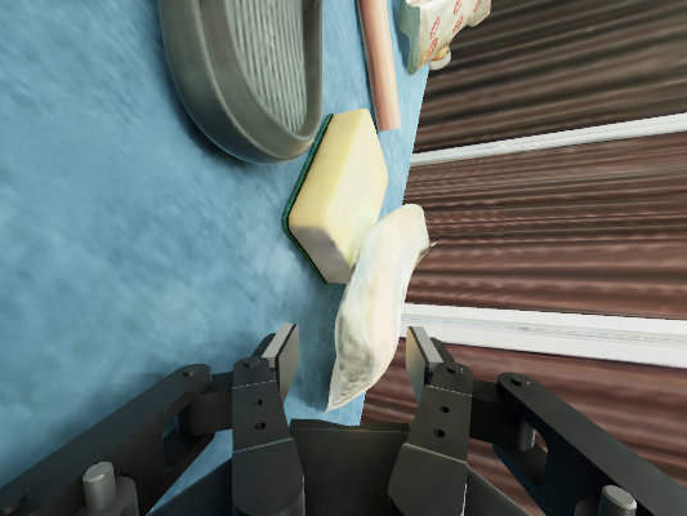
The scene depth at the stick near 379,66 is twenty-nine centimetres.
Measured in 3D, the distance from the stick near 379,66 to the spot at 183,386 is thirty-one centimetres.
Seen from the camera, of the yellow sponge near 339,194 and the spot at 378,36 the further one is the spot at 378,36.
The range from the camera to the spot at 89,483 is six centimetres.
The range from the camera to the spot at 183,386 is nine centimetres.
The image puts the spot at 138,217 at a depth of eleven centimetres.
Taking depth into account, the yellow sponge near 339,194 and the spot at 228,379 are twelve centimetres apart.
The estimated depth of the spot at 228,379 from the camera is eleven centimetres.
